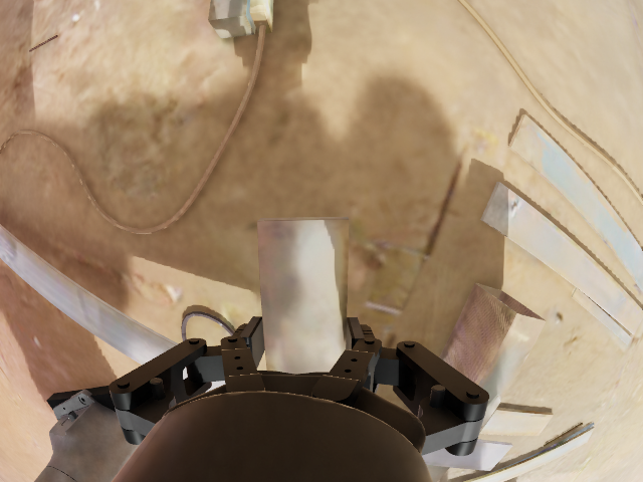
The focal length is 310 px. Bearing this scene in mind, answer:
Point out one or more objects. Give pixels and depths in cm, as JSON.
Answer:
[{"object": "reddish-brown cord", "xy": [192, 196], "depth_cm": 30.0}, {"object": "thick rectangular bar", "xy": [487, 318], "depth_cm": 27.8}, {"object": "long grey metal bar", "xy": [130, 338], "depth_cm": 26.5}]

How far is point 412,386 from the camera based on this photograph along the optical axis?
130mm

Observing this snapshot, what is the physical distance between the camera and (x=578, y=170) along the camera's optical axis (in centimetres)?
29.3

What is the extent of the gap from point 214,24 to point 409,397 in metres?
0.335

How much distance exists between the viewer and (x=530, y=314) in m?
0.265

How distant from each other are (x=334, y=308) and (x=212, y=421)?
5.21 inches

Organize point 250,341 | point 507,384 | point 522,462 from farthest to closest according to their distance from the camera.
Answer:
point 522,462 > point 507,384 > point 250,341

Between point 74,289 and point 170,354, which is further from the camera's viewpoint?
point 74,289

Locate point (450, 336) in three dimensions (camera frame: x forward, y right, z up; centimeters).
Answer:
(33.6, 15.5, -11.5)

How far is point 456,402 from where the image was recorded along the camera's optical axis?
8.7 cm

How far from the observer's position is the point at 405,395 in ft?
0.402

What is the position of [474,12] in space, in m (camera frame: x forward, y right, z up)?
(0.256, 0.177, 0.264)

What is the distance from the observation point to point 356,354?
4.54 inches

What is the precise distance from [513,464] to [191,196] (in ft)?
2.300

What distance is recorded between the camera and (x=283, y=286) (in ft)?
0.564

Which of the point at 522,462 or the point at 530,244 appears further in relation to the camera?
the point at 522,462

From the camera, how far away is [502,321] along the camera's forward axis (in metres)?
0.252

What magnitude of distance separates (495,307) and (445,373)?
0.210 meters
